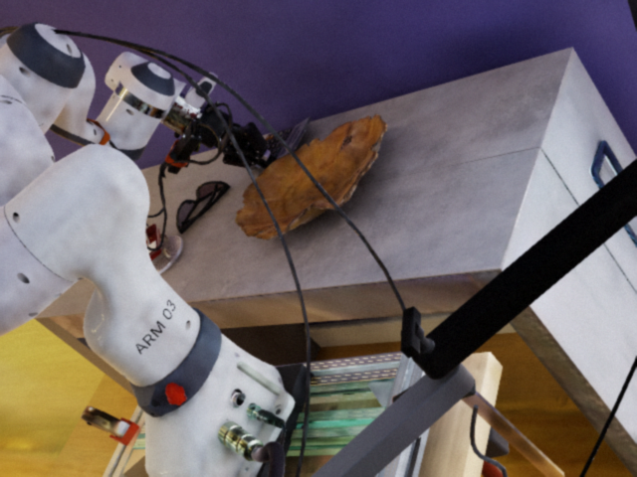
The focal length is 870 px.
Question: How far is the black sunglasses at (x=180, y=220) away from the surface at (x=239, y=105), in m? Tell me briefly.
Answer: That's roughly 0.27 meters.

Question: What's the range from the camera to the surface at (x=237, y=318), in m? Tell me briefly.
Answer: Its depth is about 1.54 meters.

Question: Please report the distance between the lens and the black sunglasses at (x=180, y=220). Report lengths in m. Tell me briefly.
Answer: The black sunglasses at (x=180, y=220) sits about 1.77 meters away.

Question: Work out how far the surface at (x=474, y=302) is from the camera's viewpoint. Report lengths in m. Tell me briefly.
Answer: About 0.59 meters from the camera.

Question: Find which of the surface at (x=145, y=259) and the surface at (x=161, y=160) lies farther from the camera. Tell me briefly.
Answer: The surface at (x=161, y=160) is more distant.

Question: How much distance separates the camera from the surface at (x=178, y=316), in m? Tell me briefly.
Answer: About 0.98 meters.

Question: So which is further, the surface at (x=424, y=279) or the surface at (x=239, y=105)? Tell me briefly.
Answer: That's the surface at (x=239, y=105).

